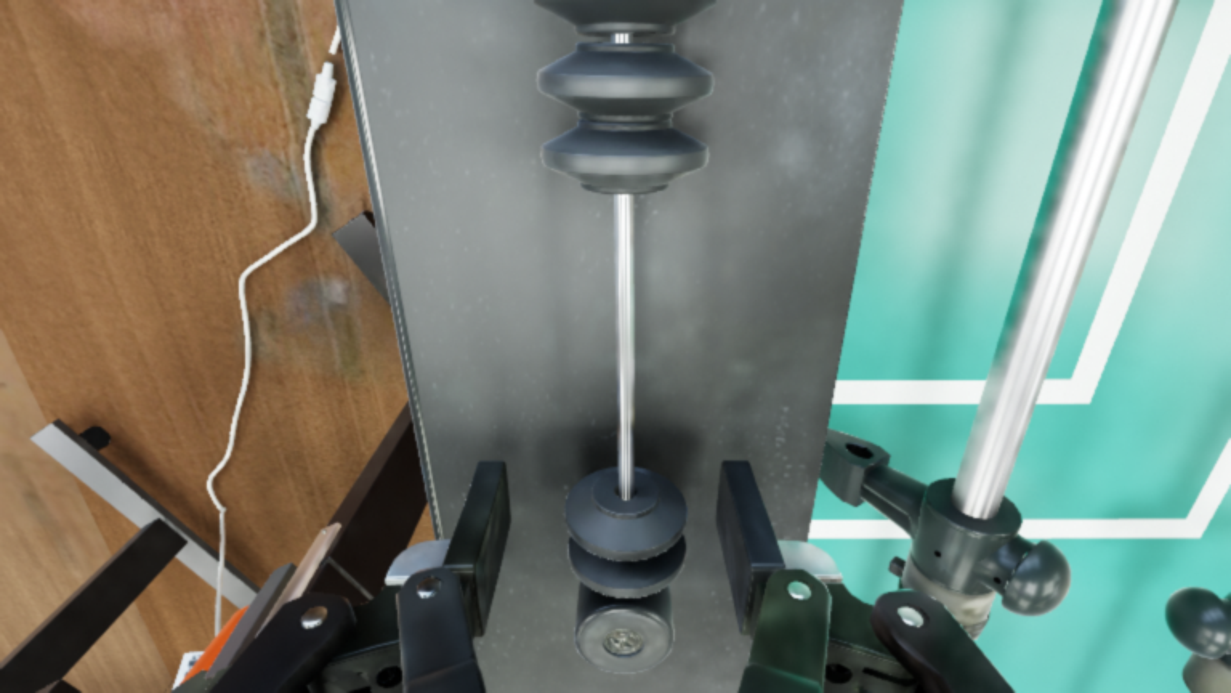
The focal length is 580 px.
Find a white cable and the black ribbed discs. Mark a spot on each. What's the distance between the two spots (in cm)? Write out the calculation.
White cable: at (324, 98), depth ≈ 89.7 cm
Black ribbed discs: at (654, 517), depth ≈ 14.1 cm
Gap across the image ≈ 62.7 cm
Depth gap = 89.7 − 14.1 = 75.6 cm
Straight-line distance = √(gap across the image² + depth gap²) = √(62.7² + 75.6²) = 98.2 cm
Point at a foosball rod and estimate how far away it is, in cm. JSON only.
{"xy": [1114, 72], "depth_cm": 15.2}
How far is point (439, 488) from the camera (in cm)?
17.1
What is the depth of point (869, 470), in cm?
25.4
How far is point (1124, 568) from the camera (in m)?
0.338
